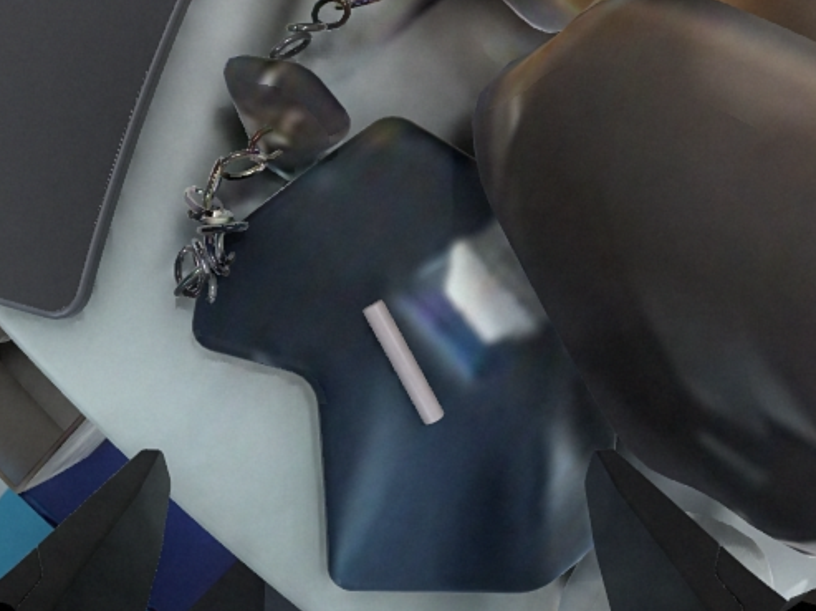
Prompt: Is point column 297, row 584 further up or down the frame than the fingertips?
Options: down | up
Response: down

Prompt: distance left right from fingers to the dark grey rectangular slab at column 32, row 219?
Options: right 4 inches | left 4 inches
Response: left 4 inches

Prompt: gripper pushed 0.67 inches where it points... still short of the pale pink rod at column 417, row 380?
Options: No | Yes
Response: Yes

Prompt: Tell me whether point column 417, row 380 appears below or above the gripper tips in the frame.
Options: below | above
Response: above

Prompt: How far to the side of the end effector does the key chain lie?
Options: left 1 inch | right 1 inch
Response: left 1 inch

